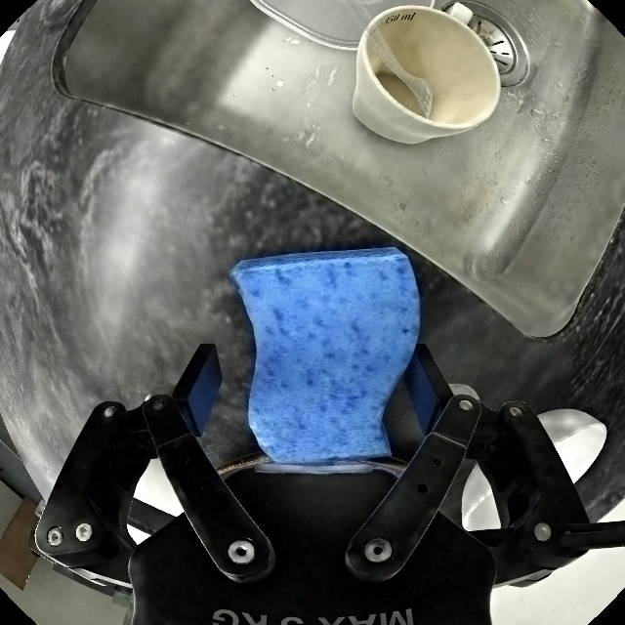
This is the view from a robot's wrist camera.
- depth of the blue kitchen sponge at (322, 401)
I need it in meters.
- 0.129 m.
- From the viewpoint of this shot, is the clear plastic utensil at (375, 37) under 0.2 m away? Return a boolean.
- True
